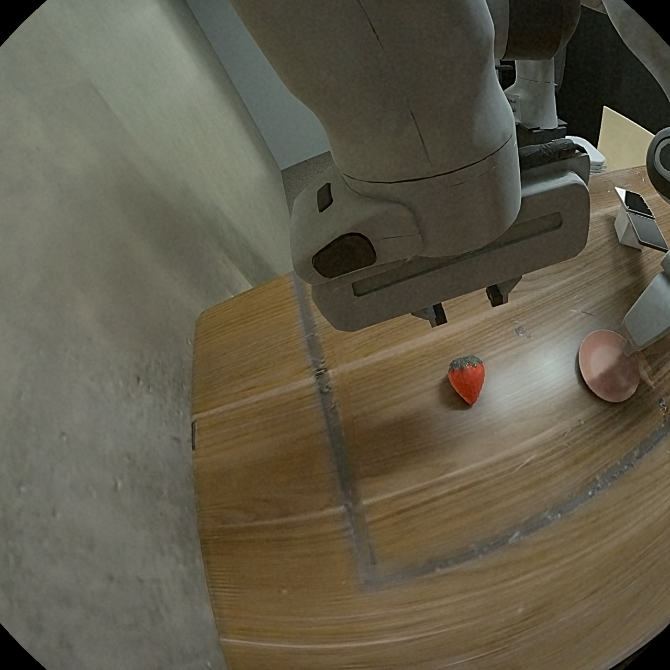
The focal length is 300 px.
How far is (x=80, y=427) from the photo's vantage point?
23.5cm

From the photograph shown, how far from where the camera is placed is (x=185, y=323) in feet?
1.672

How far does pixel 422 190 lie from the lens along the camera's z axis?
102 millimetres

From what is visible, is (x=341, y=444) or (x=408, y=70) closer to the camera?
(x=408, y=70)

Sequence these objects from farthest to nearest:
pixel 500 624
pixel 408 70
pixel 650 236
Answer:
pixel 650 236, pixel 500 624, pixel 408 70

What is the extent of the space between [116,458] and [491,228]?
0.401 meters

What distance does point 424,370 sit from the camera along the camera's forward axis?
0.361 meters

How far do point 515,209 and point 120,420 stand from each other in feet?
1.381

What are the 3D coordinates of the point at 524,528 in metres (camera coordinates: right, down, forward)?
(0.198, 0.203, 0.230)

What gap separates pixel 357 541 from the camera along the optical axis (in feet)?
0.921

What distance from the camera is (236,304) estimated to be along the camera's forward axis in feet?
1.736

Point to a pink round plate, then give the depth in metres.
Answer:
(599, 346), 0.288 metres

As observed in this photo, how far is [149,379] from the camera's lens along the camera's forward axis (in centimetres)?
37.5

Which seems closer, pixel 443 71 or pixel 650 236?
pixel 443 71

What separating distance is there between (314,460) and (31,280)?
400mm

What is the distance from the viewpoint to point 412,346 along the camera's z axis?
1.258 ft

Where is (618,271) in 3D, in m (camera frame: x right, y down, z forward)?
(0.447, -0.099, 0.324)

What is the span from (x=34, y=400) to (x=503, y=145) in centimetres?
39.5
